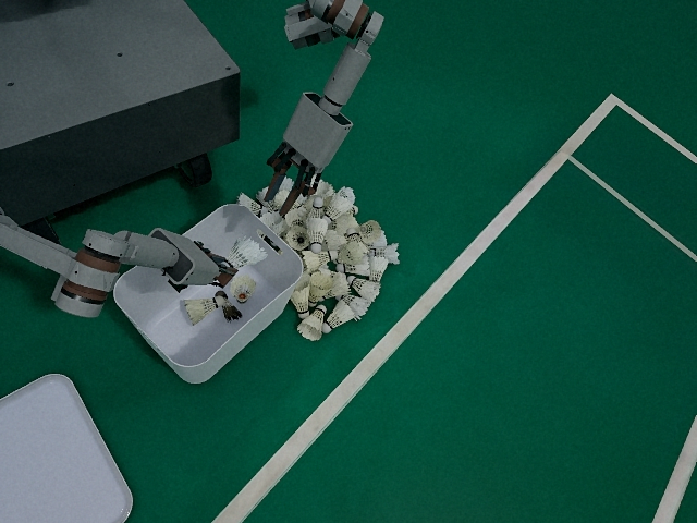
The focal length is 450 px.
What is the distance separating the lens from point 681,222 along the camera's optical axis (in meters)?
1.574

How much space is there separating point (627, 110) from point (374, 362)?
151.4cm

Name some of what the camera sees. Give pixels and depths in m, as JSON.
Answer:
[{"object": "white shuttlecock", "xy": [249, 251], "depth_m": 0.841}, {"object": "cream shuttlecock", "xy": [314, 264], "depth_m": 1.106}]

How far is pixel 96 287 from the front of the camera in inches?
19.79

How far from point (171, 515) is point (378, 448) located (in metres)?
0.438

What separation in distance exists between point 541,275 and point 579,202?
356 mm

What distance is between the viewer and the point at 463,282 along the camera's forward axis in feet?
4.159

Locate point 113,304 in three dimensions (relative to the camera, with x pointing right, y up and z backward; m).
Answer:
(-0.534, -0.098, -1.036)

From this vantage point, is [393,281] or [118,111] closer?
[118,111]

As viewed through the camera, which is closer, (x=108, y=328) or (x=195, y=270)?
(x=195, y=270)

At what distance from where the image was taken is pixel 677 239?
1.534 meters

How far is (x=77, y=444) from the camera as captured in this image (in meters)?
0.897

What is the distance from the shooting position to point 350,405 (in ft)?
3.436

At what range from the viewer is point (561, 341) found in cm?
125.0

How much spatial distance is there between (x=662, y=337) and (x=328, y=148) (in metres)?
1.206

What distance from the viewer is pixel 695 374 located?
1298 mm

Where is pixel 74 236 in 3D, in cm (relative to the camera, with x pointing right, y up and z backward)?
(-65.4, 5.9, -108.7)

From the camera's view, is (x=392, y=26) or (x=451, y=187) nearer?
(x=451, y=187)
